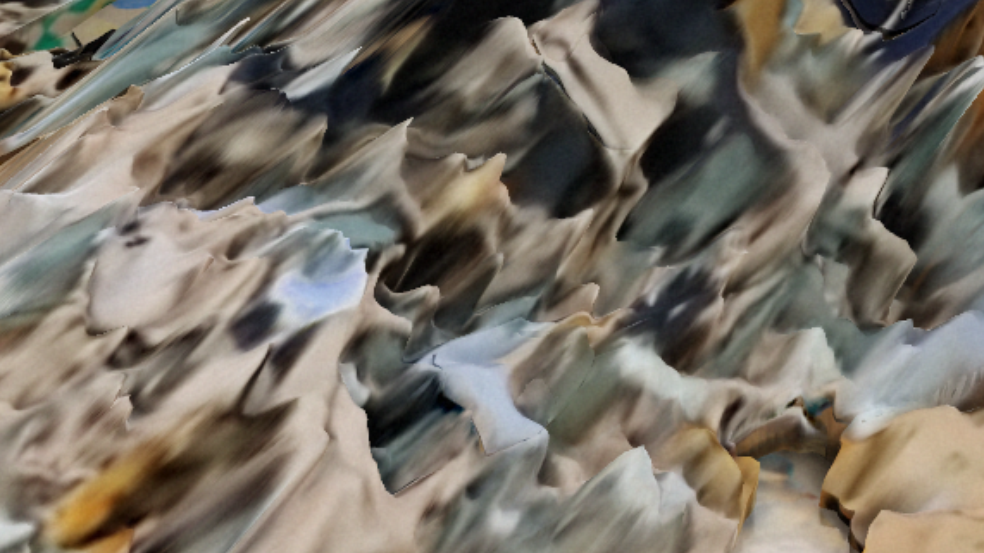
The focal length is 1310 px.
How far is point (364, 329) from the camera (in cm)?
51.5
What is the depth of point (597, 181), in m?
0.548
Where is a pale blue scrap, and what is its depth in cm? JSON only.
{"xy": [523, 398], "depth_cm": 52.1}
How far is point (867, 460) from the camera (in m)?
0.508
